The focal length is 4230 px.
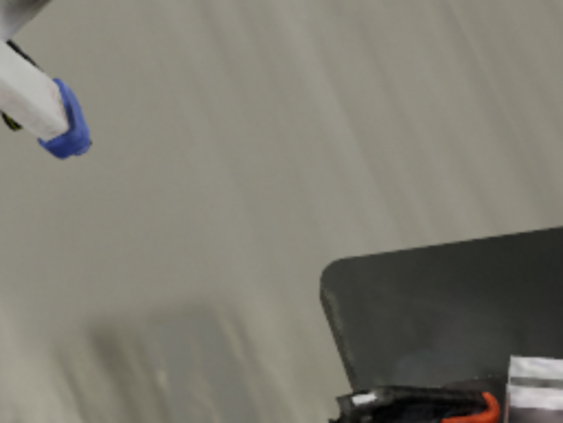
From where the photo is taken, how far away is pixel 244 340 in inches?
151.65

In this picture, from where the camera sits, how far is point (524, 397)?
2.678 m

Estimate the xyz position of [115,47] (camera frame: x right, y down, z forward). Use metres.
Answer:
(-0.163, -0.161, 4.141)

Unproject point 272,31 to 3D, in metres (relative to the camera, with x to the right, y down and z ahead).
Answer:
(-0.009, -0.177, 4.171)

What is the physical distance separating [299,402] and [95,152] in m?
0.376

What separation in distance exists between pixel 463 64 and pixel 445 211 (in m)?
0.214

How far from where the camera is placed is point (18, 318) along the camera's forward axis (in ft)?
12.650

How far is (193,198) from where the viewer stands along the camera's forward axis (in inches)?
157.00

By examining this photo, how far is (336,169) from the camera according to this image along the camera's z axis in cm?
402.8

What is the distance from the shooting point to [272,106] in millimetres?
4090

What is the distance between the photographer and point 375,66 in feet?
13.588

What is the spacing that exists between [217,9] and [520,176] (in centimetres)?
36.9

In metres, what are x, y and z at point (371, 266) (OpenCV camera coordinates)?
(0.060, 0.037, 2.834)

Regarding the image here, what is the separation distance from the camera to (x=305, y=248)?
3946 mm

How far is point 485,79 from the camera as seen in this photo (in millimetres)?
4137

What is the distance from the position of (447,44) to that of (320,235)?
310mm

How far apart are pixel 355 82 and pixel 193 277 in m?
0.323
